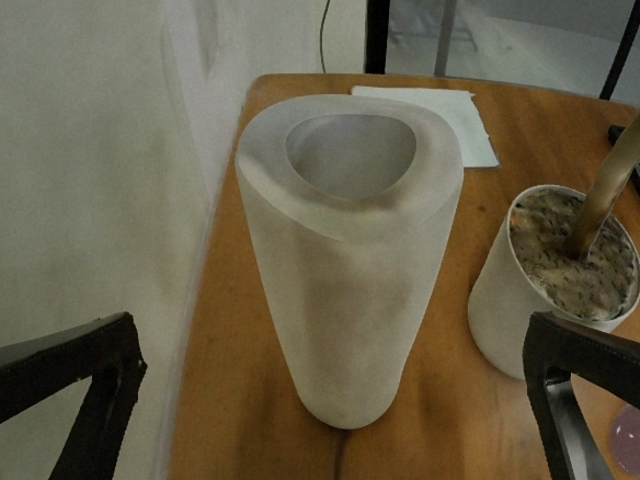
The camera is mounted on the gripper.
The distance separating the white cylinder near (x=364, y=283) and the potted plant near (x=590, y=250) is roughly 19 cm.
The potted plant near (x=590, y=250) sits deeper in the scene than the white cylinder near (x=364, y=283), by 10 cm.
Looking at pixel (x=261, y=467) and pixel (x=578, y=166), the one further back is pixel (x=578, y=166).
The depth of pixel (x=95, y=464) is 7 cm.
